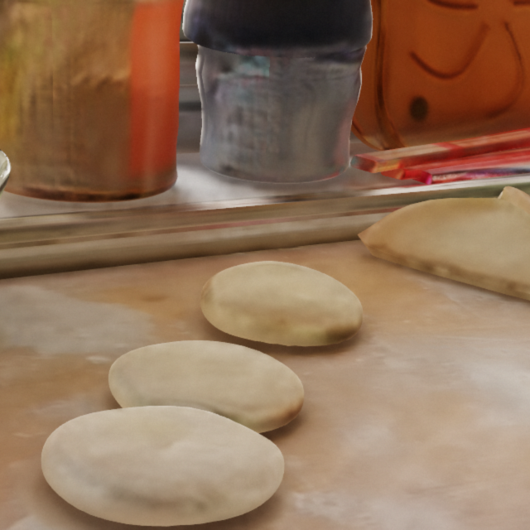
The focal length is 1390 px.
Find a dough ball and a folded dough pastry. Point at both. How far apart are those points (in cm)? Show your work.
Dough ball: pixel (247, 293), depth ≈ 47.4 cm
Folded dough pastry: pixel (508, 240), depth ≈ 55.5 cm
Gap across the image ≈ 10.1 cm
Depth gap = 55.5 − 47.4 = 8.1 cm
Distance = √(gap across the image² + depth gap²) = √(10.1² + 8.1²) = 12.9 cm
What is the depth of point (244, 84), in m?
0.620
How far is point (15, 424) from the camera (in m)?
0.397
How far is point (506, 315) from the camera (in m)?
0.526
